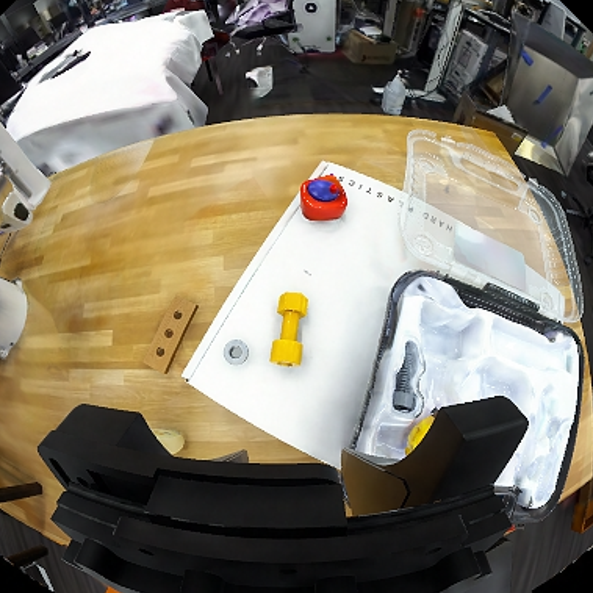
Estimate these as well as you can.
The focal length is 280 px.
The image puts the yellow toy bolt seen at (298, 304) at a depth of 0.26 m.
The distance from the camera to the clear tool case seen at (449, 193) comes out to 0.34 m.
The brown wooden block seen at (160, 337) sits 0.38 m from the camera.
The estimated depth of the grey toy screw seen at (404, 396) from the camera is 0.20 m.
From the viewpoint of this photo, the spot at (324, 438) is 0.24 m away.
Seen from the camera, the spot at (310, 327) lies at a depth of 0.28 m.
